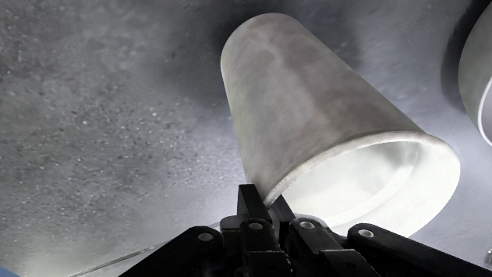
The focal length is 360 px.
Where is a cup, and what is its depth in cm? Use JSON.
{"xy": [302, 95], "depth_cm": 16.3}
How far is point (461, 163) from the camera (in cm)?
40.6
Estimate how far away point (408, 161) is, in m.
0.176
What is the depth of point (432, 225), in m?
0.494
